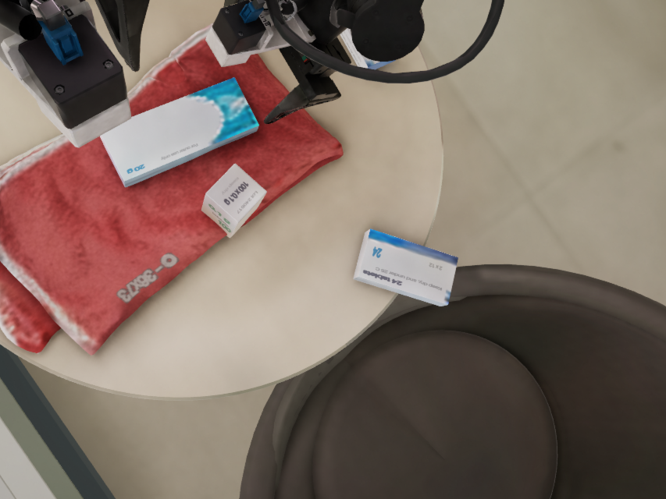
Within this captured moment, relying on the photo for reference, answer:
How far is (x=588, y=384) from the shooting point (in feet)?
3.487

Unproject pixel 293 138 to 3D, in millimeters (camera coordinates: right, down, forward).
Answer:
(-44, -123, 718)

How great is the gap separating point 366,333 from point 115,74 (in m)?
0.882

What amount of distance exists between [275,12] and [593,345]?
788 millimetres

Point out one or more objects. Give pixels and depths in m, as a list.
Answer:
- small white box (238, 189): 0.627 m

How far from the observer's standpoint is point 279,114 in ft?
2.080

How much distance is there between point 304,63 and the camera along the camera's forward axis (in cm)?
58.6

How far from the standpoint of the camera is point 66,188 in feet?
2.136

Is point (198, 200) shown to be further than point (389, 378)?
No

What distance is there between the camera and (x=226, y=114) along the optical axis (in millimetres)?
690

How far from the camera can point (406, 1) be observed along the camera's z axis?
1.591 ft

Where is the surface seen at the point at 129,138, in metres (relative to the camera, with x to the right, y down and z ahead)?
(-0.207, -0.114, 0.659)

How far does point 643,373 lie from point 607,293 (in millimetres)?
132

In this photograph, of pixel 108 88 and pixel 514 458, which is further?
pixel 514 458

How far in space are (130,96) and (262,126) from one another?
0.144 m

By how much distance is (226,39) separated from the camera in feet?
1.729

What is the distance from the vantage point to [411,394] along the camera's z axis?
1042mm

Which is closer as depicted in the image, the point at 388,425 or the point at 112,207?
the point at 112,207
